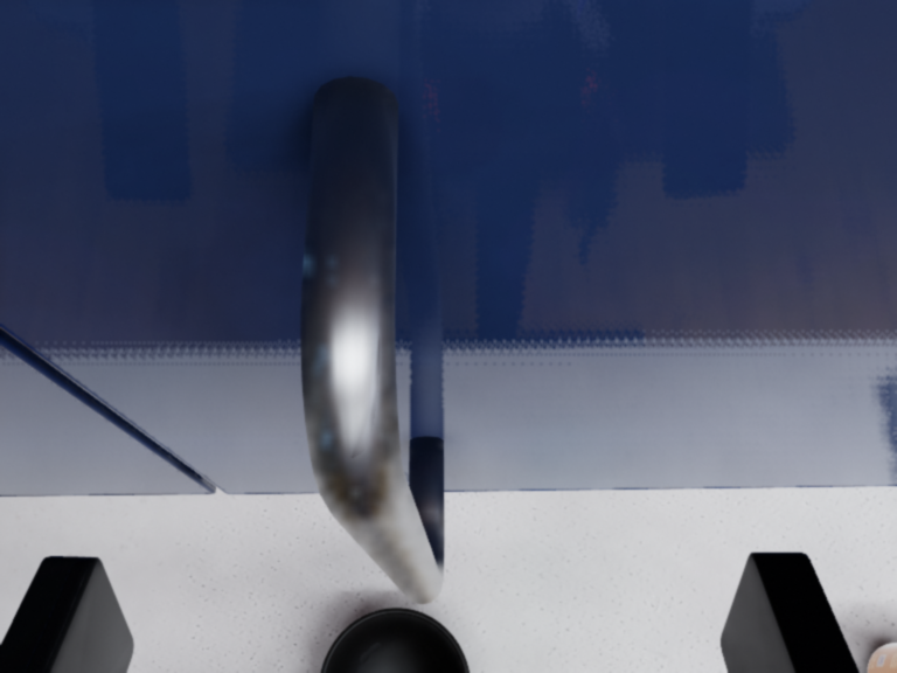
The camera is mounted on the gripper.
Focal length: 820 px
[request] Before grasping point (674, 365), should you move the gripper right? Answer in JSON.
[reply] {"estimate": true}
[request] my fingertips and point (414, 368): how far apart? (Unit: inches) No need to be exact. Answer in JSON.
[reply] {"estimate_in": 1}
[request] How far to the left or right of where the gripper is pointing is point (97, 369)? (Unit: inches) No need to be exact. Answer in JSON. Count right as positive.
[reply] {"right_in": -2}
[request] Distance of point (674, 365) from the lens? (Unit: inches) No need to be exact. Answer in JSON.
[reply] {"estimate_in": 5}
